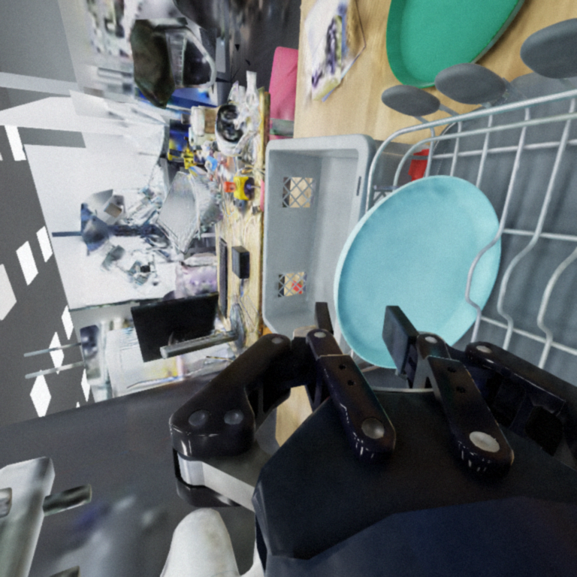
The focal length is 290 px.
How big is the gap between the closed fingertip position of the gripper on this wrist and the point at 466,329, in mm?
206

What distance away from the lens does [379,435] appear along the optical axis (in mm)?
70

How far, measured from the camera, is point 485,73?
20.7 centimetres

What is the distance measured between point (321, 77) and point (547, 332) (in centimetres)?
54.4

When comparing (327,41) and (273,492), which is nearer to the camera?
(273,492)

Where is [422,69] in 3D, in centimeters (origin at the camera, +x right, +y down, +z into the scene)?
(17.4, -28.5, 37.5)

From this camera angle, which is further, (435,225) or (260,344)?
(435,225)

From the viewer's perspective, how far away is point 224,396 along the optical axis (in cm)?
8.8

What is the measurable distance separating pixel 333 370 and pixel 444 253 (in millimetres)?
249

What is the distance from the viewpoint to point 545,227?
0.865 ft

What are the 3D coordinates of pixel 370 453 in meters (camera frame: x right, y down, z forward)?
(0.019, 0.039, 0.068)

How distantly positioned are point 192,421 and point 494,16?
453 millimetres

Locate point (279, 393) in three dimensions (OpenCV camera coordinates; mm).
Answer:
(-4, 45, 123)

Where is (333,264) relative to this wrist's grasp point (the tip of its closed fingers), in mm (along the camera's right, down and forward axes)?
(58, -69, 441)

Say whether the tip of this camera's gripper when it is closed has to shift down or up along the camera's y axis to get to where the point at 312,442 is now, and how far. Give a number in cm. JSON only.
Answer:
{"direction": "down", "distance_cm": 2.3}

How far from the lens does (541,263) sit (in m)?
0.268

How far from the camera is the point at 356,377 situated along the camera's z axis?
0.299ft

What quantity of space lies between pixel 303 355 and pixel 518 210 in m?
0.291

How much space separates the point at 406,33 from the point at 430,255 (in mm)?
328

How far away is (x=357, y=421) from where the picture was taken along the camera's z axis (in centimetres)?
7.5

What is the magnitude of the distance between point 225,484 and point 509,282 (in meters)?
0.330

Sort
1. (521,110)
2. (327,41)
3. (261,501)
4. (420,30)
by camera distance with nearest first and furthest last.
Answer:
(261,501), (521,110), (420,30), (327,41)

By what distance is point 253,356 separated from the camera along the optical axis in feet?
0.355

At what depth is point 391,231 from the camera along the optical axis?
0.261 m

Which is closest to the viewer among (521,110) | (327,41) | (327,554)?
(327,554)

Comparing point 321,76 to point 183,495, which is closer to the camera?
point 183,495

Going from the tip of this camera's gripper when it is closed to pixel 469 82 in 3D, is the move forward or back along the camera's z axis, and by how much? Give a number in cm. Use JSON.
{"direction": "forward", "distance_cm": 4.5}
